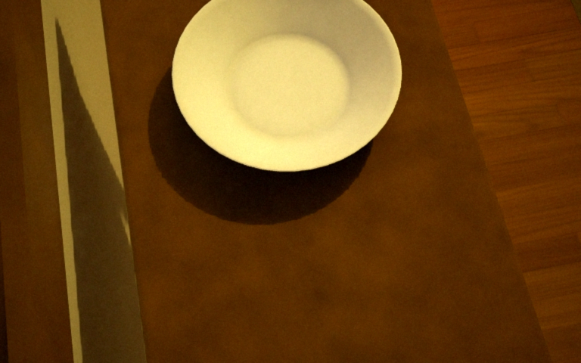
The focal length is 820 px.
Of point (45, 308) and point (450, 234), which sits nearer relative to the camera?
point (45, 308)

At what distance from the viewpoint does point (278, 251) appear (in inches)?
23.98

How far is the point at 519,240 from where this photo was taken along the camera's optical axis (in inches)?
56.24

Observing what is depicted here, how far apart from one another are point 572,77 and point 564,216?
291mm

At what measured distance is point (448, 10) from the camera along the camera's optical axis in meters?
1.633

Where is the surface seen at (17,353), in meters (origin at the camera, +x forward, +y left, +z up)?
(0.291, 0.096, -0.061)

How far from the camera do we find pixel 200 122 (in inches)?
24.39

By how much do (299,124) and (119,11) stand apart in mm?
190

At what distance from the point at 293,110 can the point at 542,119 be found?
3.267ft

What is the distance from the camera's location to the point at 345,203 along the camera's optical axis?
625mm

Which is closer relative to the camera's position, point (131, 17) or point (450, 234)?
point (450, 234)

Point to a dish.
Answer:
(318,99)

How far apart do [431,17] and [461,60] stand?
0.915m

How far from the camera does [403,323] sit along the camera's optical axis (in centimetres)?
58.6

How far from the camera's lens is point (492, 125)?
4.997ft

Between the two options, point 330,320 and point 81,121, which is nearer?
point 330,320

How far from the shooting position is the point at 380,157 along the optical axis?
0.642 m

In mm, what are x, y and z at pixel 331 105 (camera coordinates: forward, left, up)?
(653, -33, 60)
